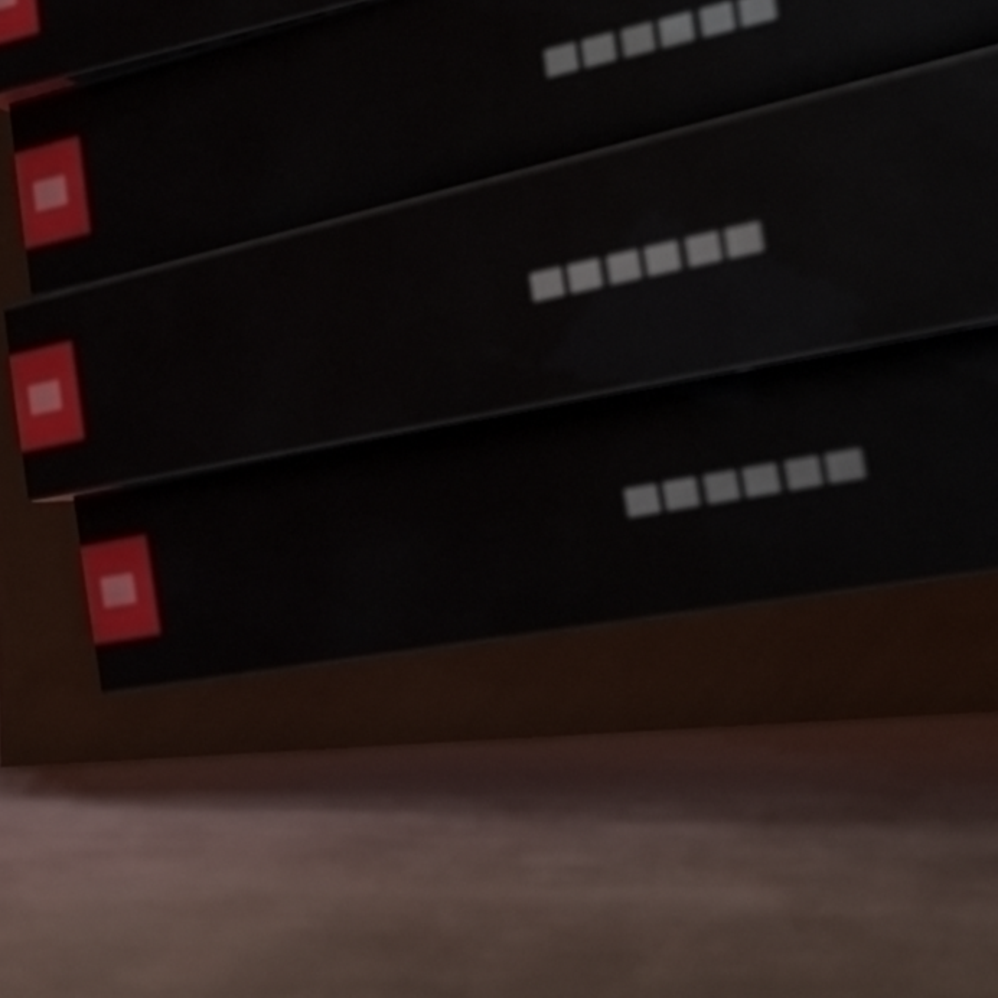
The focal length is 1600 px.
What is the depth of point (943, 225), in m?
0.165
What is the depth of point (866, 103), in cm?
16.9
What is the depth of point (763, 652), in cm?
29.8
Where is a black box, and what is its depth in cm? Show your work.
Position in the image: (359, 342)
Edge pixels: (505, 173), (566, 404)
Size in the image = sqrt((566 - 505)^2 + (404 - 173)^2) = 239 px
Real size ≈ 2.8 cm
Distance = focal length * real size / size in the image = 1600 * 2.8 / 239 = 18.7 cm
